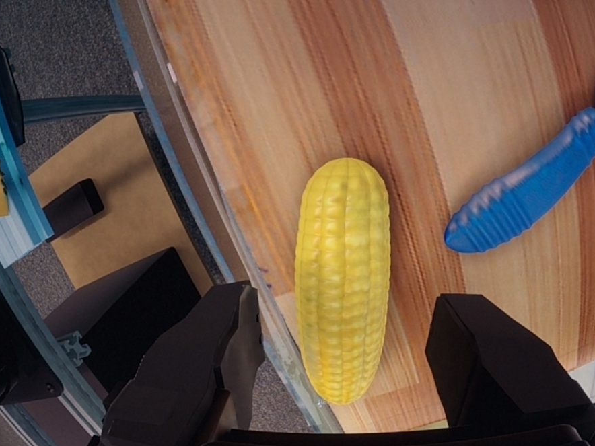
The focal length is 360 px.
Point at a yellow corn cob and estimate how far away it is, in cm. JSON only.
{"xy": [338, 315], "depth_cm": 10.9}
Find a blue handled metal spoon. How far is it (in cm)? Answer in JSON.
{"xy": [503, 220], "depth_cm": 11.5}
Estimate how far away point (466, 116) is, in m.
0.11
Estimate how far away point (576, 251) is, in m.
0.14
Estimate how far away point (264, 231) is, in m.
0.13
